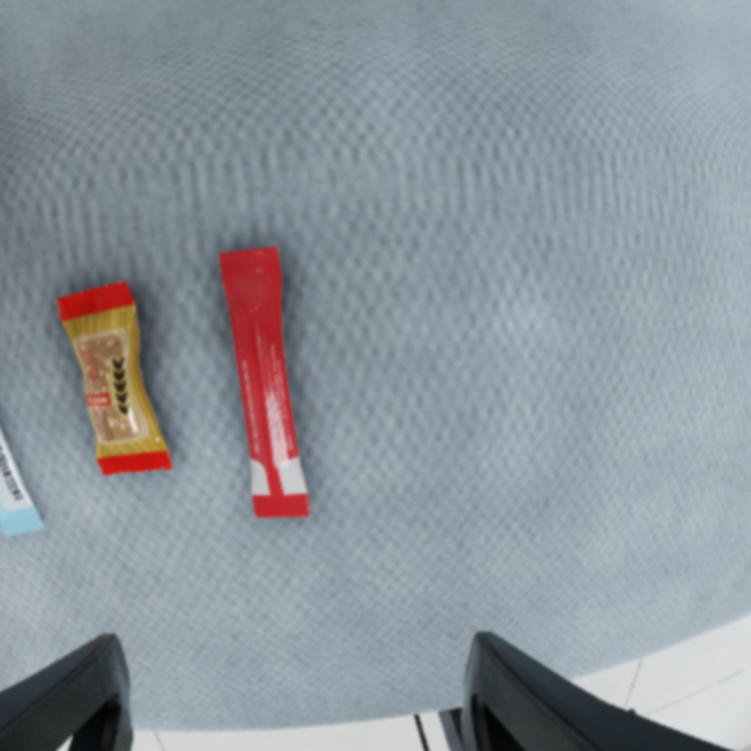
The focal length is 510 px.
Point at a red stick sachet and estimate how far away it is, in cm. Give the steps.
Pixel: (285, 479)
Edge pixels: (248, 250), (281, 515)
Span in pixels = √((281 − 248)² + (515 − 250)²) = 267 px
Real span ≈ 9.7 cm
Depth = focal length × real span / span in pixels = 510 × 9.7 / 267 = 18.5 cm
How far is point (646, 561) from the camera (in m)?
0.22
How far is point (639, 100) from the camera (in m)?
0.15
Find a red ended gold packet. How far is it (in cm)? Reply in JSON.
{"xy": [107, 354], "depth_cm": 16.4}
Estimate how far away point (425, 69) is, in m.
0.15
